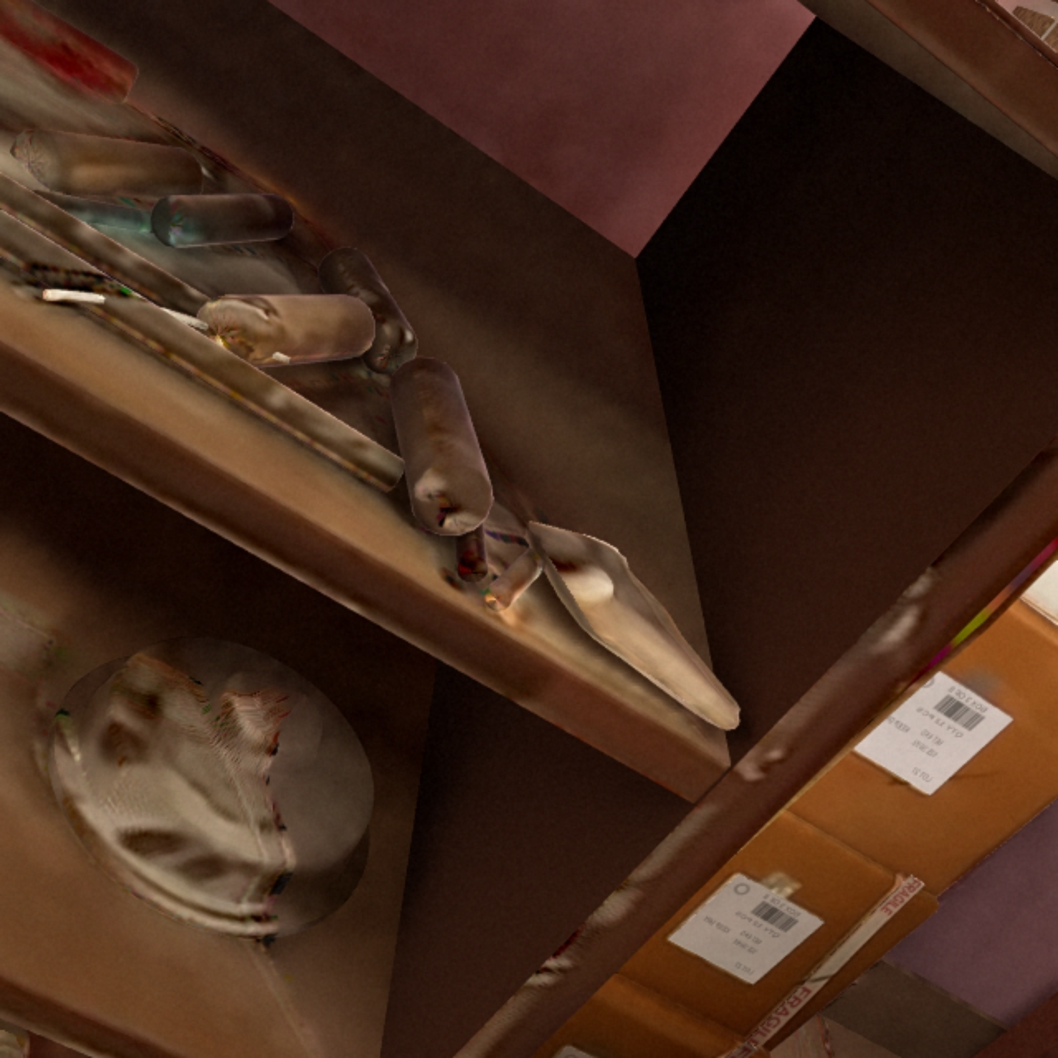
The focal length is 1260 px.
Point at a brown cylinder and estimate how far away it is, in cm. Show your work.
Location: (420, 419)
Edge pixels: (400, 454), (477, 438)
Span in the image = √((477 − 400)² + (454 − 438)²) = 79 px
True span ≈ 2.6 cm
Distance from the camera = focal length × true span / span in the image = 1260 × 2.6 / 79 = 41.5 cm
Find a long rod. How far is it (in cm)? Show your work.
Location: (47, 268)
Edge pixels: (184, 369), (205, 335)
Span in the image = √((205 − 184)² + (369 − 335)²) = 40 px
True span ≈ 1.2 cm
Distance from the camera = focal length × true span / span in the image = 1260 × 1.2 / 40 = 37.8 cm
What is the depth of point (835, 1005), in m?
1.26
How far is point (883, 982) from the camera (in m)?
1.25
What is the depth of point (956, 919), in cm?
121.9
